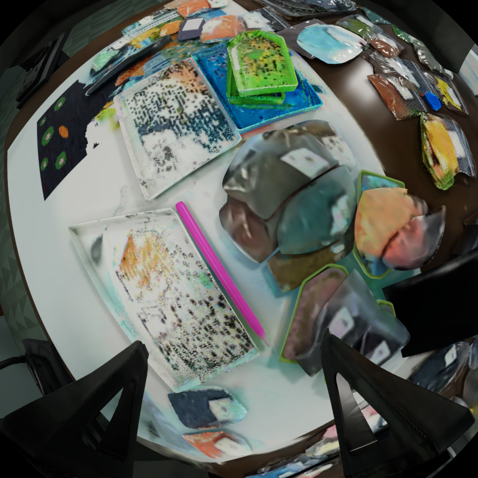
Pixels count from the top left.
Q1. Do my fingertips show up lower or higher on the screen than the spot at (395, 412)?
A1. higher

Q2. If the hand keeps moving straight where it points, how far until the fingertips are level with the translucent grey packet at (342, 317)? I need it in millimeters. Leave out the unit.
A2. 33

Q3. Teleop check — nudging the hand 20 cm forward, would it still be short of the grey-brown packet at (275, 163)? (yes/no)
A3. no

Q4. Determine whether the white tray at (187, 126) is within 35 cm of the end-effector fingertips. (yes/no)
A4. yes

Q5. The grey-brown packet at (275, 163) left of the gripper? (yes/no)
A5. no

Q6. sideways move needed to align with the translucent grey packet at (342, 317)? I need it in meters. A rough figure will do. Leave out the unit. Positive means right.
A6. +0.07

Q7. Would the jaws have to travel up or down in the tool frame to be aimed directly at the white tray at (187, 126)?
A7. up

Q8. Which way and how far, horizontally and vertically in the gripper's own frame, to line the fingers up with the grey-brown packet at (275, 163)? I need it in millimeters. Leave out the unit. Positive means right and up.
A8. (+28, +80)

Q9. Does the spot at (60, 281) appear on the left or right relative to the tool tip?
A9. left

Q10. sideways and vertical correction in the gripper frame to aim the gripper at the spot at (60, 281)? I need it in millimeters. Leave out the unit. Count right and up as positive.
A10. (-178, -17)

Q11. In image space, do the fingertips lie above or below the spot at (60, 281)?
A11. below

